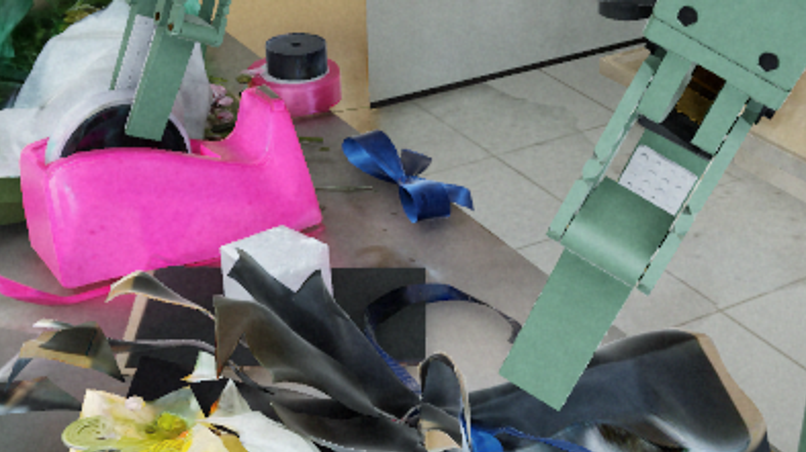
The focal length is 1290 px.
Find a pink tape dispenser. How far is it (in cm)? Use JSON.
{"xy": [148, 211], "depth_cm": 82.8}
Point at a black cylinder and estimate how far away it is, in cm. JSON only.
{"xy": [285, 50], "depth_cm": 106.5}
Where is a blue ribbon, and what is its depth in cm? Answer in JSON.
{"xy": [428, 203], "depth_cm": 89.9}
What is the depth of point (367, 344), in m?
0.584
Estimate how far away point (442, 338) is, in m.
0.788
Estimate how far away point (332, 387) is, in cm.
56.4
